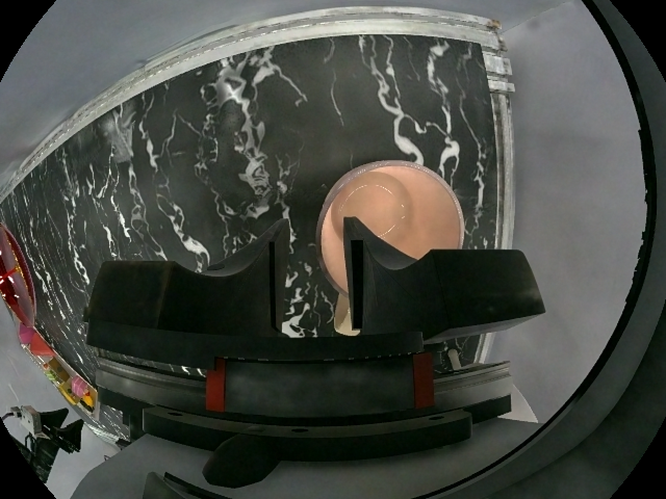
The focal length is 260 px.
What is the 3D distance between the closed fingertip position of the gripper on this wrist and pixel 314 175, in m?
0.086

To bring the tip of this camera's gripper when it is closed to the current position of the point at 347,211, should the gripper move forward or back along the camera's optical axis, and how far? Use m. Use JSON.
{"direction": "forward", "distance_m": 0.079}

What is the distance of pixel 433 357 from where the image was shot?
7.5cm

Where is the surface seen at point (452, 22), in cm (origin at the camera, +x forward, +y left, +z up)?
(16.9, -12.2, 23.3)

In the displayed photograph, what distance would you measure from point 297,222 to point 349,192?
0.055m

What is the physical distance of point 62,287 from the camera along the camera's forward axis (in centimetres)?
24.6

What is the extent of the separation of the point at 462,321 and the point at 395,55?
238 mm

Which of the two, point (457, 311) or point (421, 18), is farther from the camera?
point (421, 18)

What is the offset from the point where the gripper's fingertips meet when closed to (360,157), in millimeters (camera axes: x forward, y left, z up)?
(69, -32, 59)

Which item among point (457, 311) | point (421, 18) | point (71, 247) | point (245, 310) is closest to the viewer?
point (457, 311)

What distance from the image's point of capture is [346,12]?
163 millimetres

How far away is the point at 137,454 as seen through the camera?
1.7 cm

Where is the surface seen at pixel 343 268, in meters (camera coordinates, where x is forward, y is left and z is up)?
(0.183, -0.008, -0.014)

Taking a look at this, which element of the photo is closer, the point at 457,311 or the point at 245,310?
the point at 457,311

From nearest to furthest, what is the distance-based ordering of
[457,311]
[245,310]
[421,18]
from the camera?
[457,311] < [245,310] < [421,18]

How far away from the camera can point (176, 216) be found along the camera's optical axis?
0.731 ft

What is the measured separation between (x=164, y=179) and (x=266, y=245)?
0.607 ft

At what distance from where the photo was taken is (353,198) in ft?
0.717

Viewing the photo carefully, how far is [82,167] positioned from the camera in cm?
19.2

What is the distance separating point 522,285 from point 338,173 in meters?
0.198

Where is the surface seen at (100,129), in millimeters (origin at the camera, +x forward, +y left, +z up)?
(180, 260, 134)

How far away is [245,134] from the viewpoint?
200 mm

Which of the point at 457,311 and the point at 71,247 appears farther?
the point at 71,247

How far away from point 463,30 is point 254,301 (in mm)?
295

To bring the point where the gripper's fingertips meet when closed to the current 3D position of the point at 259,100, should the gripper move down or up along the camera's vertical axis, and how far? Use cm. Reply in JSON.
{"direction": "up", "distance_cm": 10.8}

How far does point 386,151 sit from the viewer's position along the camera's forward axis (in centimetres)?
21.1

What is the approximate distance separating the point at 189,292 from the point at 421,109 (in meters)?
0.231
